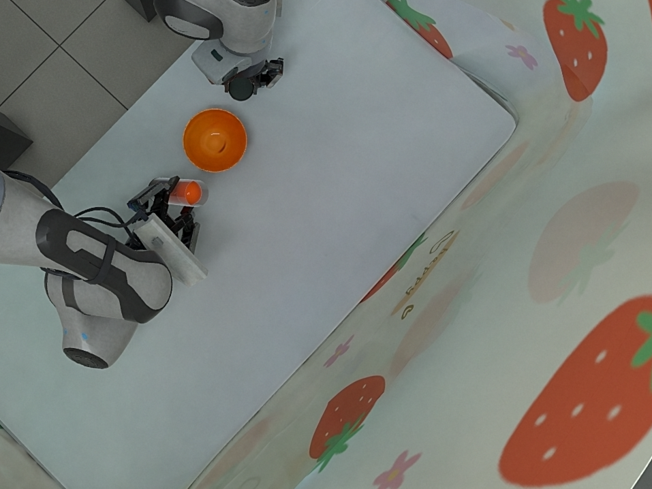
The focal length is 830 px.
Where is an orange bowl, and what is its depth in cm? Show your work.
Location: (210, 139)
Edge pixels: (182, 140), (246, 140)
Size in the image = 246 - 182 = 64 px
Physical size ≈ 11.5 cm
Distance from the camera = focal length * physical size / size in the image = 830 * 11.5 / 64 = 149.1 cm
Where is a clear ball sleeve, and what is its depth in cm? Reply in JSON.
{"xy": [175, 195], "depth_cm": 138.9}
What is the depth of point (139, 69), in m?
2.281
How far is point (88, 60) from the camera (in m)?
2.277
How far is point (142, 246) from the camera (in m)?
1.286
